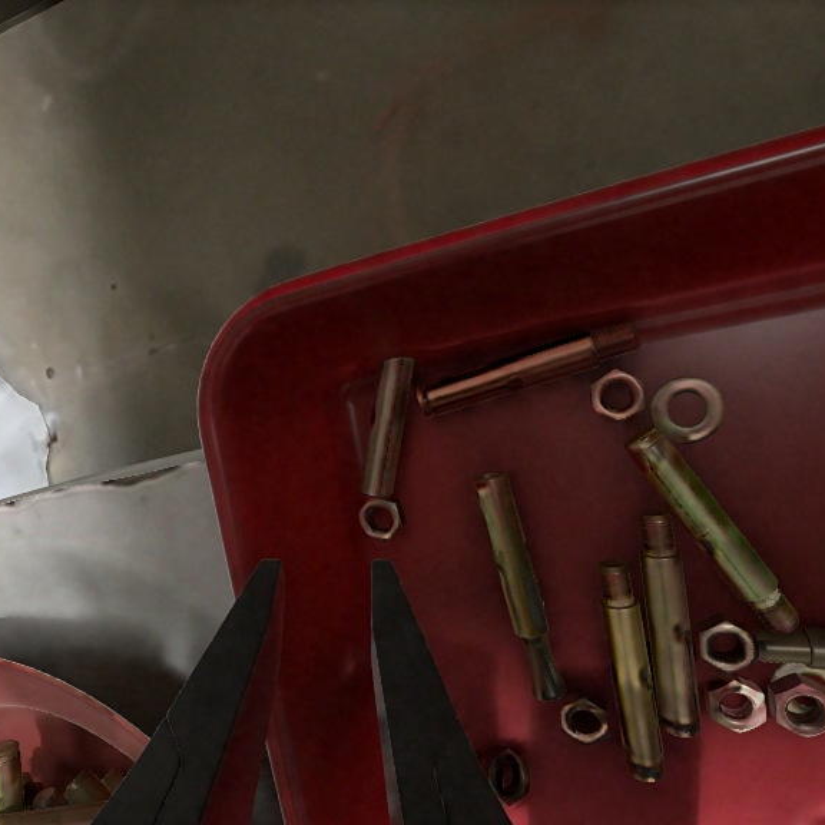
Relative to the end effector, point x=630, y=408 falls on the right.
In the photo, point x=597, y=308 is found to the right of the gripper.
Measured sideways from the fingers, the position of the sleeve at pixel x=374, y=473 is 0.010 m right.
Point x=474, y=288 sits 0.066 m from the gripper's fingertips.
